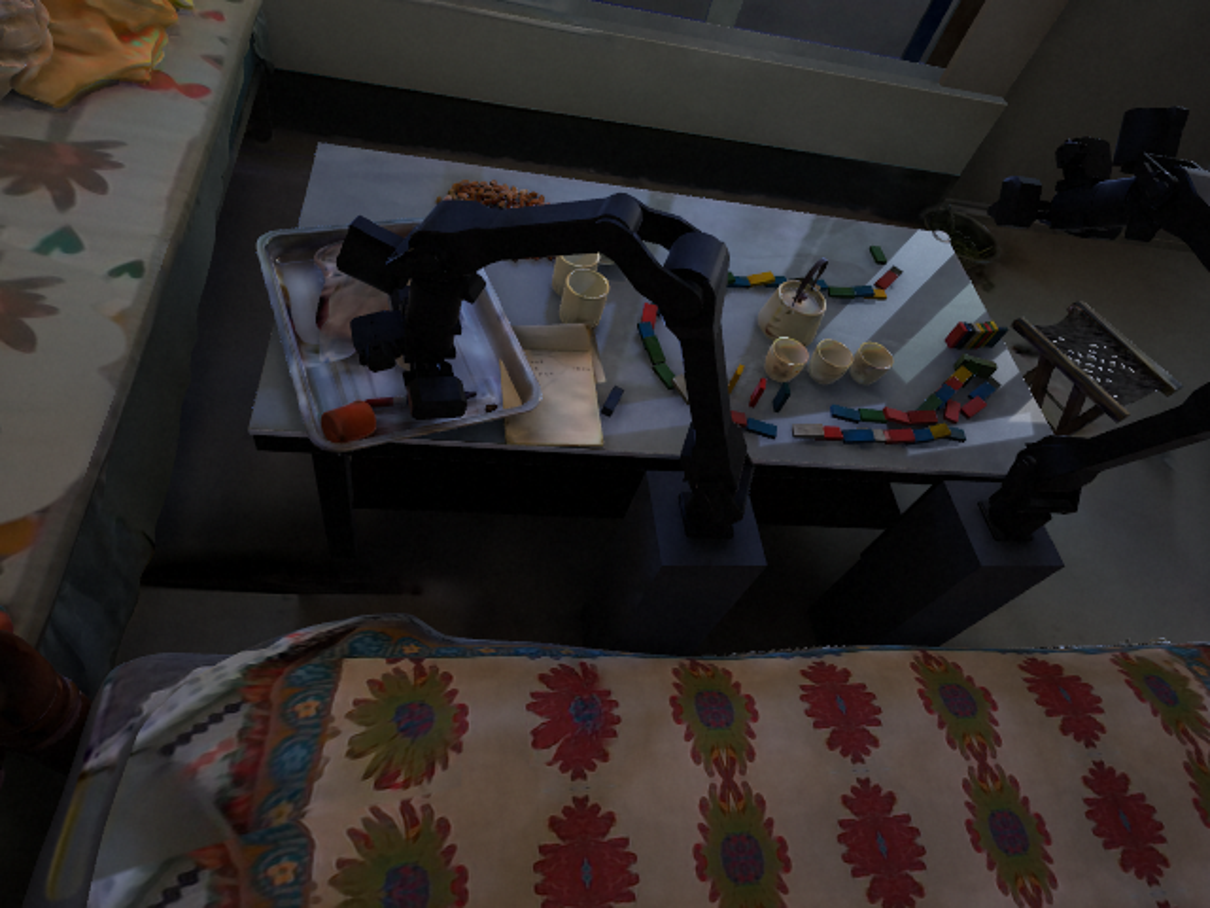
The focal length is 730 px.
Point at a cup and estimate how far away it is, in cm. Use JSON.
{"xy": [827, 350], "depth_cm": 114.5}
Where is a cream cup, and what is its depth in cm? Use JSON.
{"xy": [590, 301], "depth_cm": 104.1}
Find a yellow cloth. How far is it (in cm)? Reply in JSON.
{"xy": [129, 38], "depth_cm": 131.3}
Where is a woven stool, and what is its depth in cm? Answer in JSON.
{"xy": [1078, 326], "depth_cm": 172.5}
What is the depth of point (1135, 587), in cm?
167.2
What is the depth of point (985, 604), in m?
1.128
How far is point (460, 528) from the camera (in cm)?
138.4
